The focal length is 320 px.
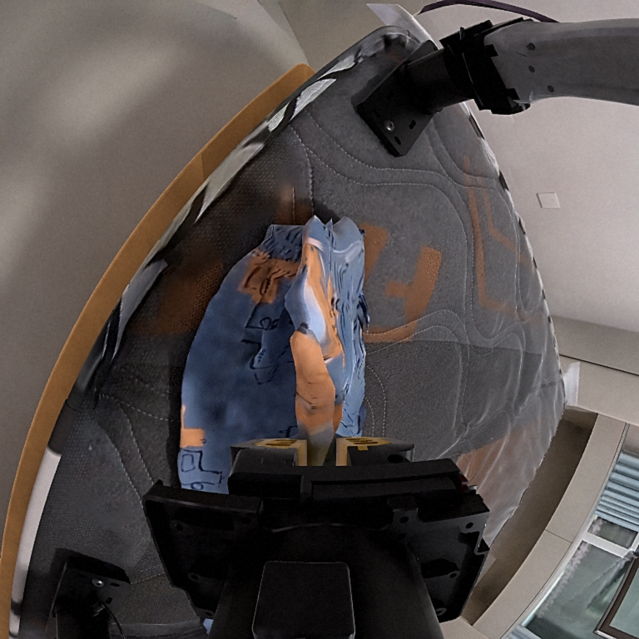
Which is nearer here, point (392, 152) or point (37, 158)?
point (392, 152)

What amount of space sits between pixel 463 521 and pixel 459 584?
0.125 feet

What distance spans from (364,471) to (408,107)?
1.093 feet

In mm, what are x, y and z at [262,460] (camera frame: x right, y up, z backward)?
(-18, -44, -91)

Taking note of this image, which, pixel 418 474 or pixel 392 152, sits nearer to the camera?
pixel 418 474

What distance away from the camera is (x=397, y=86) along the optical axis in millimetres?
257

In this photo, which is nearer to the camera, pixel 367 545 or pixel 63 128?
pixel 367 545

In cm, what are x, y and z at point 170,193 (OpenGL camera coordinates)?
(-20.9, 17.8, -38.6)

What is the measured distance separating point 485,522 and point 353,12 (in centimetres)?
92.9

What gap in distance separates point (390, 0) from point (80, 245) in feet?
2.894

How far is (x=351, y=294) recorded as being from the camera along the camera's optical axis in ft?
0.763

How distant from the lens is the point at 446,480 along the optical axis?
0.078 metres

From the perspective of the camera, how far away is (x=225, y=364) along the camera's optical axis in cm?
21.8

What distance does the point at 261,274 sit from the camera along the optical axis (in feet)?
0.732

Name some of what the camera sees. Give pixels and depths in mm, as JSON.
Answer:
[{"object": "blue patterned pants", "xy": [304, 364], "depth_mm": 154}]

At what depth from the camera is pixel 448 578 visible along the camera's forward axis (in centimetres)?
6.9

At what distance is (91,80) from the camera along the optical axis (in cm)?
45.0

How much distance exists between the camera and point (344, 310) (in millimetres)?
215
